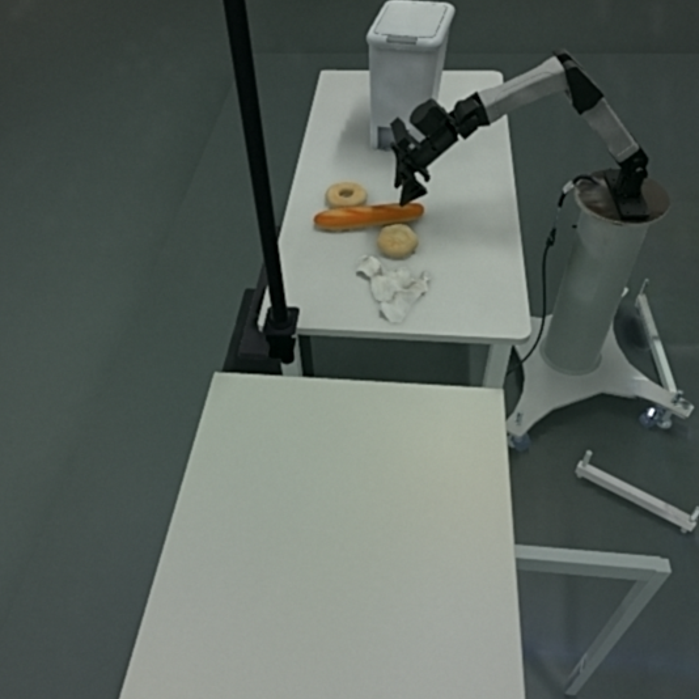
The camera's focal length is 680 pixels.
Operator: how far away is the light yellow bread roll at (394, 244) from the spot at (450, 80)
Robot: ~0.89 m
Operator: The orange brown baguette at (397, 212) or the spot at (310, 148), which one's closer?
Robot: The orange brown baguette at (397, 212) is closer to the camera.
Operator: Hey, which is nearer the camera, the tan ring bagel at (359, 193) or the white crumpled scrap at (395, 295)?
Robot: That would be the white crumpled scrap.
Operator: Depth of the light yellow bread roll at (394, 244) from the viewer?
Robot: It's about 1.63 m away.
Operator: Estimate the distance from the camera to the spot at (450, 80).
Robot: The camera is 2.22 m from the spot at (450, 80).
Operator: What's the camera depth reading for the spot at (398, 355)?
Robot: 2.44 m.
Operator: camera to the spot at (640, 331) distance pls
Robot: The camera is 2.48 m from the spot at (640, 331).
Operator: What's the depth of the spot at (653, 168) in this frame?
Robot: 3.15 m or so.
